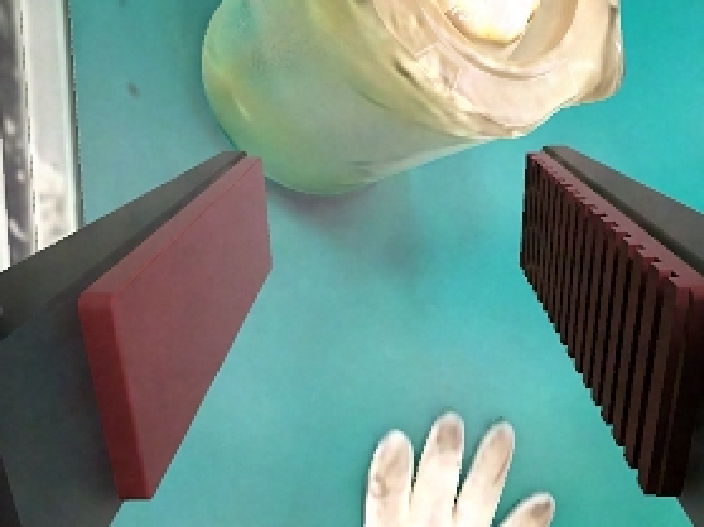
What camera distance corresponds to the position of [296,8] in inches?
9.82

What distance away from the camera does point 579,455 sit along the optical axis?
449mm

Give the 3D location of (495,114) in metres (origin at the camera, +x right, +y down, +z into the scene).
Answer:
(0.051, -0.050, 0.232)

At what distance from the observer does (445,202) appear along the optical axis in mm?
412

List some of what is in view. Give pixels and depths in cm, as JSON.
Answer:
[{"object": "wrapped film roll", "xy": [344, 79], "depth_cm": 24.4}]

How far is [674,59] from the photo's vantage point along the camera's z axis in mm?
530

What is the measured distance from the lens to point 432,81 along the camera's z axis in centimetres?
22.1

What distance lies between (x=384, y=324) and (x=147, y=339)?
324 mm

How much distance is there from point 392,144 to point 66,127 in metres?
0.132

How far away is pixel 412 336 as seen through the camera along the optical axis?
1.288 feet

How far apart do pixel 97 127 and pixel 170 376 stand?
28.0 centimetres

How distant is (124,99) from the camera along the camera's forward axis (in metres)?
0.328

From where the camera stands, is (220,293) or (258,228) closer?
(220,293)

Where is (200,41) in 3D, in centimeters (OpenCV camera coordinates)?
(-7.5, -11.0, 34.8)

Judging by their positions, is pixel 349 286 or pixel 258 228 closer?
pixel 258 228

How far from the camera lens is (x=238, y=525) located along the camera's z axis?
334 millimetres

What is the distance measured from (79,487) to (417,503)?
1.146ft
